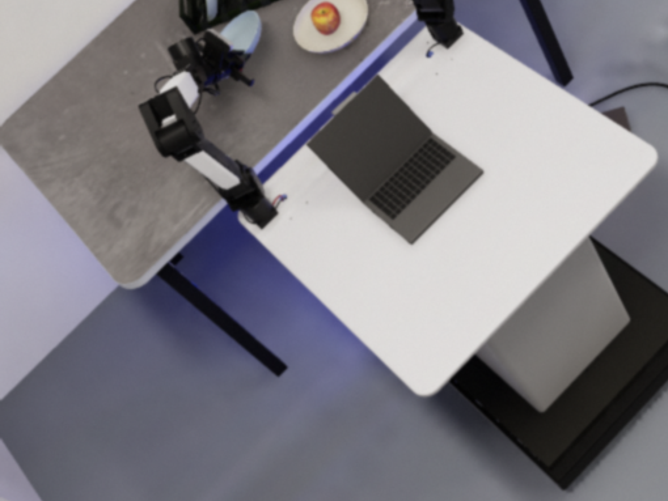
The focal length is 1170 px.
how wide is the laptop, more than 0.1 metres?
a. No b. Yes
b
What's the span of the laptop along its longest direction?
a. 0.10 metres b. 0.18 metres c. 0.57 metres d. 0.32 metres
d
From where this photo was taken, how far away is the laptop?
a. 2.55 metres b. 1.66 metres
a
